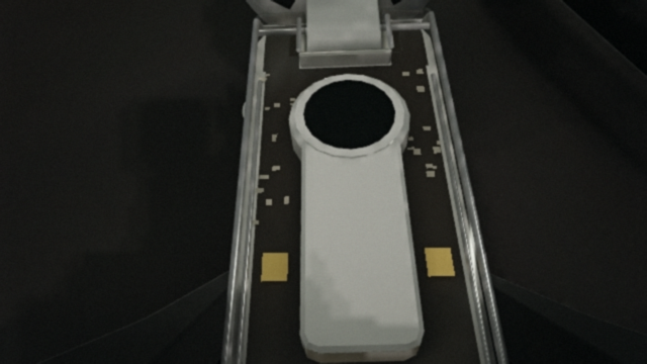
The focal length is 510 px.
Input: Please tell me the depth of the point at (492, 187) as seen from the camera. Use millimeters. Tell me briefly.
Output: Close to 164 mm.
Input: I'm wondering how far the point at (0, 307) is from the point at (587, 202). Use millimeters. Tell me briefly.
Output: About 177 mm.
Input: How far is the point at (492, 187) located from the point at (339, 113) (millimeters)? Tell me briefly.
Output: 86 mm or so.
Input: From the camera's point of view, which is nearer: the point at (587, 202) or the point at (28, 90)? Tell me briefly.
Output: The point at (587, 202) is nearer.
Input: Depth estimate for the point at (339, 113), please. Use millimeters. Tell me briefly.
Output: Around 97 mm.
Input: the depth at the point at (0, 307) (millimeters)? Tell me briefly.
Output: 141 mm.
Input: how far away is the point at (28, 76) from the camera in this shot
Use millimeters. Tell me briefly.
Output: 195 mm, roughly.
